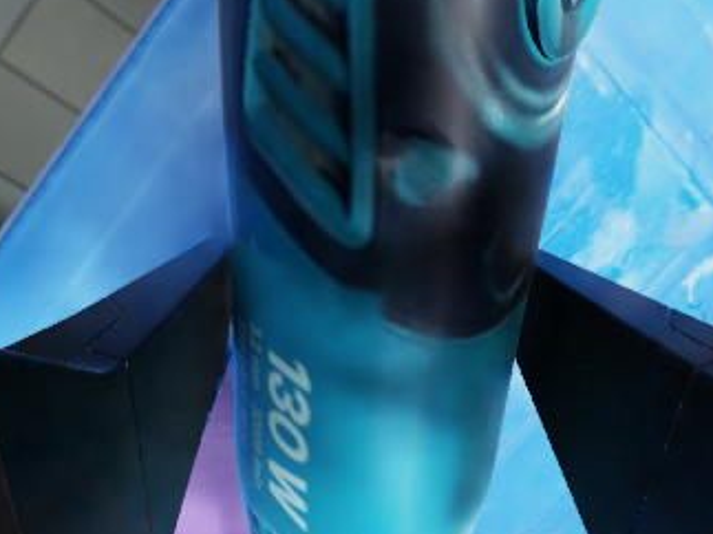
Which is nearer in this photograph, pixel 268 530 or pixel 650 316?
pixel 650 316

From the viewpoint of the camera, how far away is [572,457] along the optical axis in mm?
91

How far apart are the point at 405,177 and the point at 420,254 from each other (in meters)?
0.010

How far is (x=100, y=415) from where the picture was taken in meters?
0.055

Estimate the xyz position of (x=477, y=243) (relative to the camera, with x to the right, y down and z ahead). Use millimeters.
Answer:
(15, -3, 75)

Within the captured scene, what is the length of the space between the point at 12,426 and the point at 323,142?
44 mm

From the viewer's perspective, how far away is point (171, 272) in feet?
0.283

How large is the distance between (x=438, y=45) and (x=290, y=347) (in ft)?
0.158

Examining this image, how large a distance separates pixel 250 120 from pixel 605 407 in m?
0.062

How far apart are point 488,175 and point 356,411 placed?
0.039 metres

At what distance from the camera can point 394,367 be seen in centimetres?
8.1

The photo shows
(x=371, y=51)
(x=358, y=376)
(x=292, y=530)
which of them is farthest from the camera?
(x=292, y=530)

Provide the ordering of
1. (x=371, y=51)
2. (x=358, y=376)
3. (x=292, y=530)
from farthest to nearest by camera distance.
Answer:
(x=292, y=530) → (x=358, y=376) → (x=371, y=51)

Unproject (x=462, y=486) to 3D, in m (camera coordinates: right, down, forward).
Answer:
(0.017, 0.036, 0.099)

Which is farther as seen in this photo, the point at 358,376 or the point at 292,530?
the point at 292,530

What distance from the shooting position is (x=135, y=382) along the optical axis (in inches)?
2.49

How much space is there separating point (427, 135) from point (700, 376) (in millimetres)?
39

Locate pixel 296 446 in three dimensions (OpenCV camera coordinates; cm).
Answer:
(-1.0, 2.9, 9.4)

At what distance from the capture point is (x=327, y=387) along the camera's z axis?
0.281 ft

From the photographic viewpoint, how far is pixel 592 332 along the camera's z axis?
0.274 feet

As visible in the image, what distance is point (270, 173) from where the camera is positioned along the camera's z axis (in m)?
0.078

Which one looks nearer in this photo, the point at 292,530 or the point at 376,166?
the point at 376,166

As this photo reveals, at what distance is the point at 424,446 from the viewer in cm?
8.9
